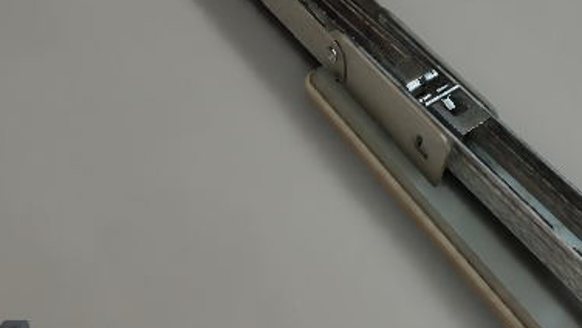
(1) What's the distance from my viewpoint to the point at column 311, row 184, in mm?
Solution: 200 mm.
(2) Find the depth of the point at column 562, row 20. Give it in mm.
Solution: 236 mm.
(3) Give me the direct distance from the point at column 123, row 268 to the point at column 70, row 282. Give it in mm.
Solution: 14 mm.
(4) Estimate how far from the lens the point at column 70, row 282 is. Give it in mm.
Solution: 185 mm.
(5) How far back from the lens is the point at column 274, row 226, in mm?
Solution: 193 mm.
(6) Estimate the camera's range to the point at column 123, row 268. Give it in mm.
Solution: 187 mm.
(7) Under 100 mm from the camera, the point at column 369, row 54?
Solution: Nope.
